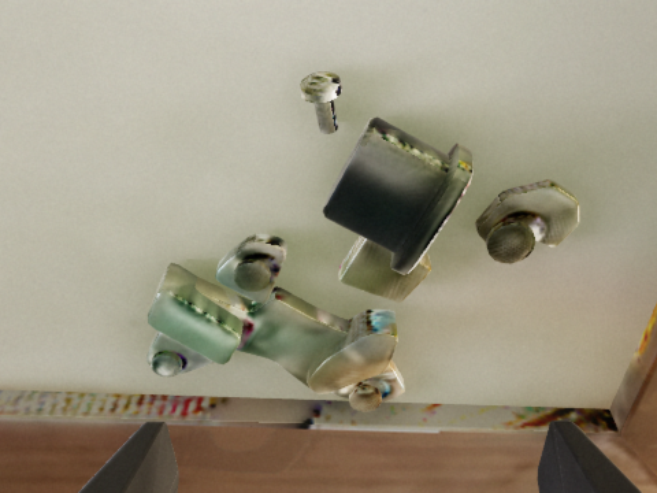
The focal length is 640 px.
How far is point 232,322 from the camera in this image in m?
0.115

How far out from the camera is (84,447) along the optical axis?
13.5 cm

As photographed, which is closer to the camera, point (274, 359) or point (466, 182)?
point (466, 182)

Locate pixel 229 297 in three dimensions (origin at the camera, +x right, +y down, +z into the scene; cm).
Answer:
(-1.8, 0.9, 11.7)

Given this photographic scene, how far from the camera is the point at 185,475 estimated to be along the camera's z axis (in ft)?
0.461

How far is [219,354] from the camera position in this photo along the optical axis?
0.117 meters

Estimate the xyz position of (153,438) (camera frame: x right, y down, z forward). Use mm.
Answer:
(-24, 27, 92)

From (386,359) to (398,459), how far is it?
0.031 meters

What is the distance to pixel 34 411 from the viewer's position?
13.1 centimetres

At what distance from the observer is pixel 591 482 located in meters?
0.079

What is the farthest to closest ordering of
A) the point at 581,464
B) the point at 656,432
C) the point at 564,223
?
the point at 656,432 > the point at 564,223 > the point at 581,464

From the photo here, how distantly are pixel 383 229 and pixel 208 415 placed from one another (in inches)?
2.37

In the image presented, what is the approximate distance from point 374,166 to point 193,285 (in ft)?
0.136

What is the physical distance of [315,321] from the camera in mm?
118

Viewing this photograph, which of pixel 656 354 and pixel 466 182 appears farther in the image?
pixel 656 354

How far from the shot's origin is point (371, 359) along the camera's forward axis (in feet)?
0.388
